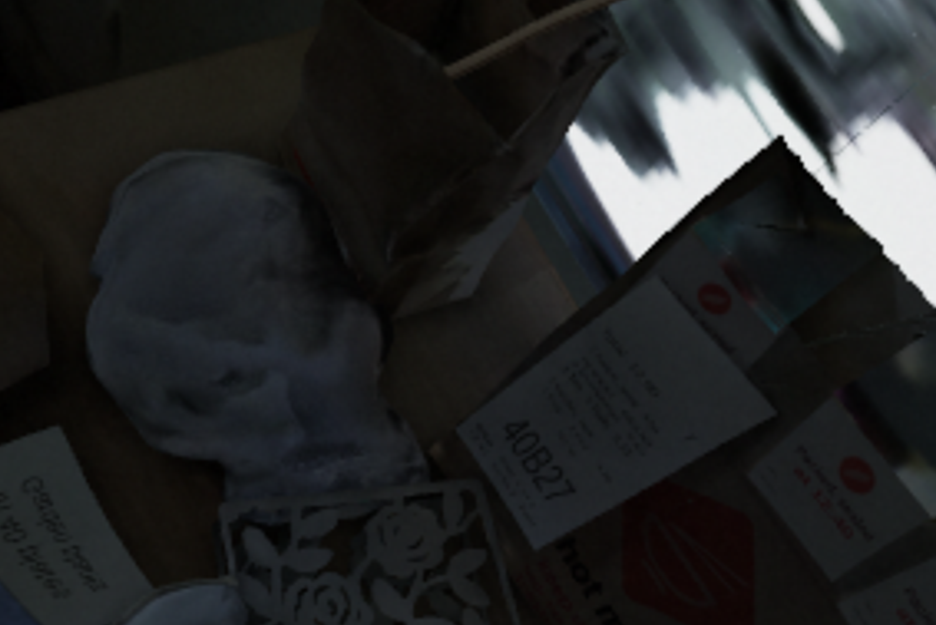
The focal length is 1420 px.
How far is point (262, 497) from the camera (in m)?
0.77
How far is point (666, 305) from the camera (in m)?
0.62
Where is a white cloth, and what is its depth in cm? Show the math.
Position in the image: (266, 375)
Opposite edges: (190, 149), (279, 495)
Size in the image = sqrt((279 - 190)**2 + (495 - 149)**2) = 357 px
Physical size ~ 20.9 cm
Distance = focal length * physical size / size in the image = 1420 * 20.9 / 357 = 83.1 cm
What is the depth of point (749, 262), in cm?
59.6
